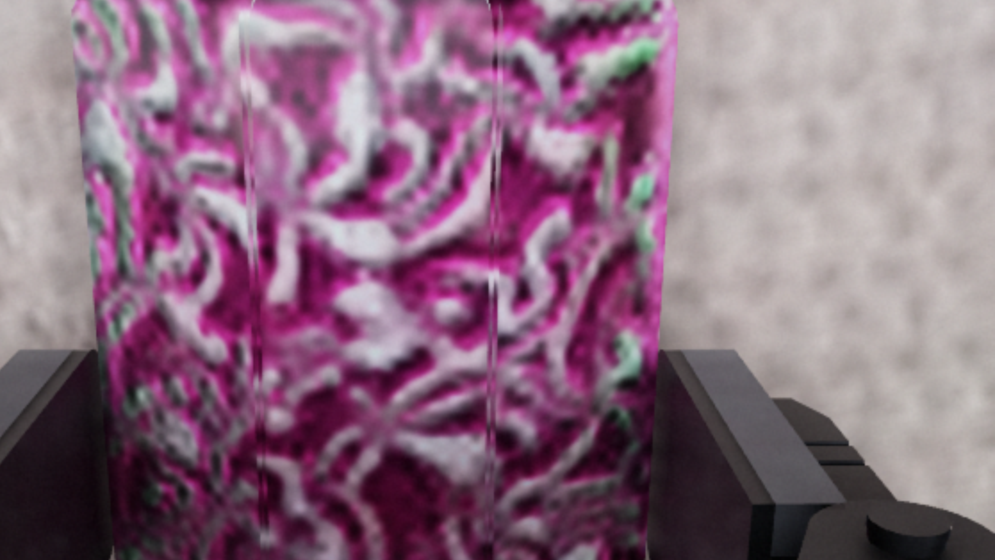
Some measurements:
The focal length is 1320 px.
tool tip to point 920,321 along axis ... 2.9 cm
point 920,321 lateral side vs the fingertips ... right
